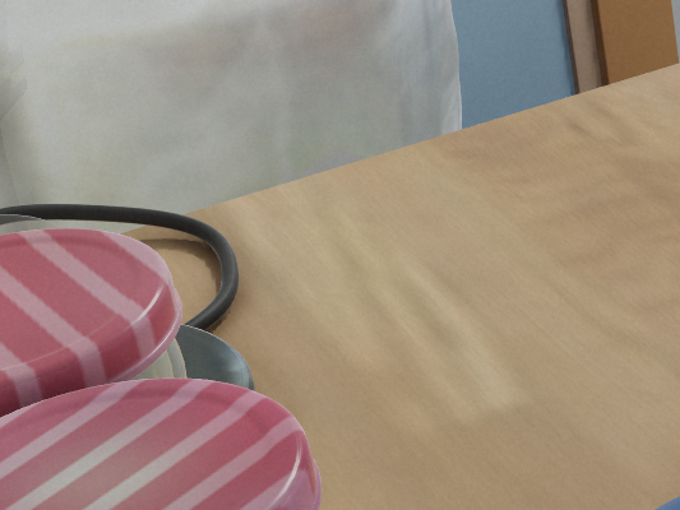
depth at the point at (610, 226): 1.002 meters
depth at the point at (466, 497): 0.833 meters
depth at the point at (650, 117): 1.094 meters
